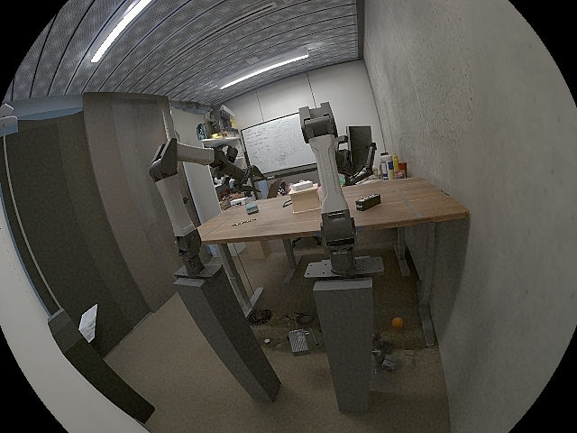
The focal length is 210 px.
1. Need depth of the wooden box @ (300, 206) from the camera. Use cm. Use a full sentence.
Looking through the camera, the wooden box @ (300, 206) is about 108.1 centimeters away.
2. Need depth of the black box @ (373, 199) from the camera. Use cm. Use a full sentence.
Looking through the camera, the black box @ (373, 199) is about 91.3 centimeters away.
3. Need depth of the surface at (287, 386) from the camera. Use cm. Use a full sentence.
Looking through the camera, the surface at (287, 386) is about 95.1 centimeters away.
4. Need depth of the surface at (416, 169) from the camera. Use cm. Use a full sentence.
Looking through the camera, the surface at (416, 169) is about 135.1 centimeters away.
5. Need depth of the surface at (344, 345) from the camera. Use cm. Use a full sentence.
Looking through the camera, the surface at (344, 345) is about 52.5 centimeters away.
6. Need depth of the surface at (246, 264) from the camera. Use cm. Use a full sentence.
Looking through the camera, the surface at (246, 264) is about 257.9 centimeters away.
